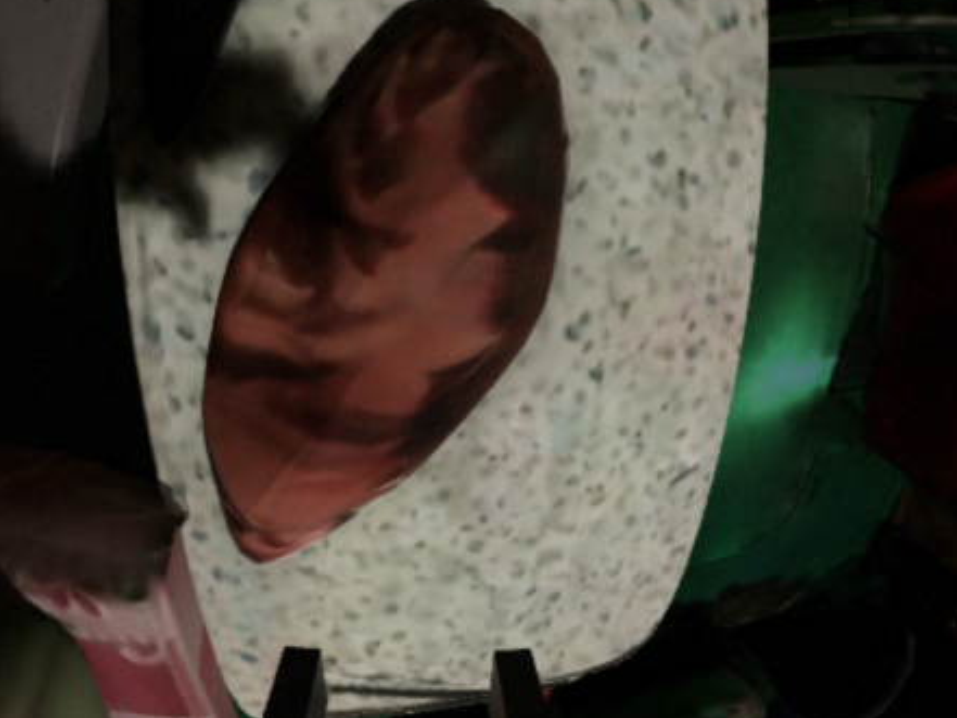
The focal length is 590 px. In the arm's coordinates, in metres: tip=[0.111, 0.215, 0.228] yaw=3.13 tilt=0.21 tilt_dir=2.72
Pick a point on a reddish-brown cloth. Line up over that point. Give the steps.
Reddish-brown cloth: at (369, 211)
Going straight down, the gripper lands at: (344, 403)
Error right in the image ≈ 0.011 m
Error up in the image ≈ 0.076 m
Image right, in the arm's axes = (cos(yaw), sin(yaw)) = (cos(3.13), sin(3.13)) = (-1.000, 0.012)
Image up, in the arm's axes = (-sin(yaw), cos(yaw)) = (-0.012, -1.000)
Move = error right * image right + error up * image up = 0.011 * (-1.000, 0.012) + 0.076 * (-0.012, -1.000) = (-0.012, -0.076) m
Target = tip + move = (0.111, 0.215) + (-0.012, -0.076) = (0.099, 0.139) m
Length of the move = sqrt((-0.012)^2 + (-0.076)^2) = 0.077 m
Lined up already (within 0.02 m)? 0.077 >= 0.02, so no
